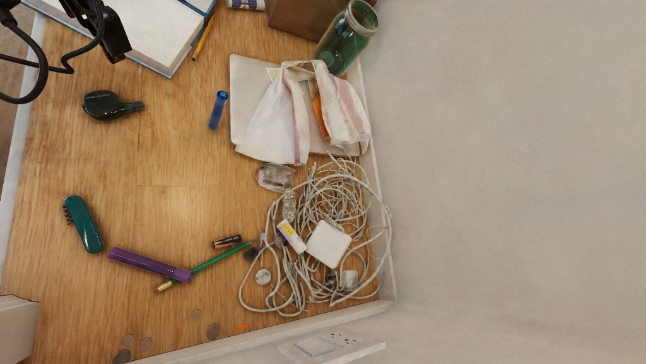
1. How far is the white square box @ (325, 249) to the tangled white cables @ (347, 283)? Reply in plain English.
roughly 3.4 inches
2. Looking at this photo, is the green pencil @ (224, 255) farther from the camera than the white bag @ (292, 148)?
No
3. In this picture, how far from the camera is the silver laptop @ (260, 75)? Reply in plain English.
Close to 23.5 inches.
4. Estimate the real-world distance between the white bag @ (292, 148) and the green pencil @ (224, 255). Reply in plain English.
About 9.7 inches apart.
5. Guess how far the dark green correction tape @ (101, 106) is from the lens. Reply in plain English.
The camera is 16.9 inches from the dark green correction tape @ (101, 106).
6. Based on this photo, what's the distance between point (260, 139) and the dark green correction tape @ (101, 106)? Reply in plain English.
approx 10.1 inches
